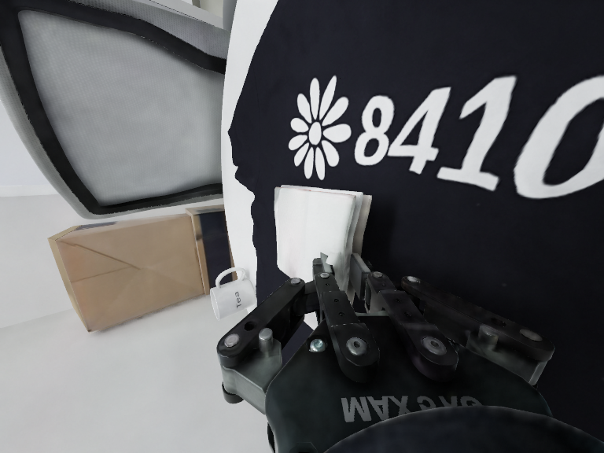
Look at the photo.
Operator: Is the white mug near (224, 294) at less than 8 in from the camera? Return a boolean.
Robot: False
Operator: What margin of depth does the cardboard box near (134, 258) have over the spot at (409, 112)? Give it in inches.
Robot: ~35.9 in
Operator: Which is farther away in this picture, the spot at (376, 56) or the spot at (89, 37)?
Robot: The spot at (89, 37)
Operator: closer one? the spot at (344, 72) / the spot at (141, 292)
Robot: The spot at (344, 72)
